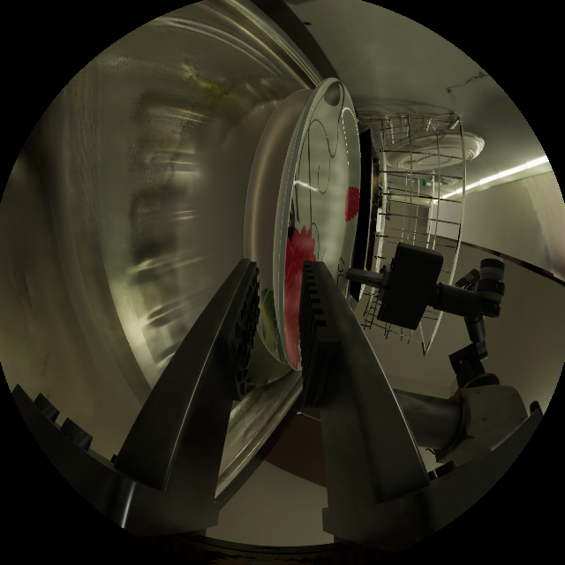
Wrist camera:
Check the distance from my fingertips to the wire dish rack near x=455, y=261.
408 millimetres.
On which side, left or right, of the fingers is the point at x=195, y=99?
Left.
Looking at the image, how far left or right of the fingertips is the point at x=287, y=267?
Right by 2 millimetres.
Which way to the point at x=357, y=164 from the tool tip, left or right?
Right.
How far ahead, along the approach direction, is the point at x=287, y=267 from the gripper fingers?
55 millimetres.
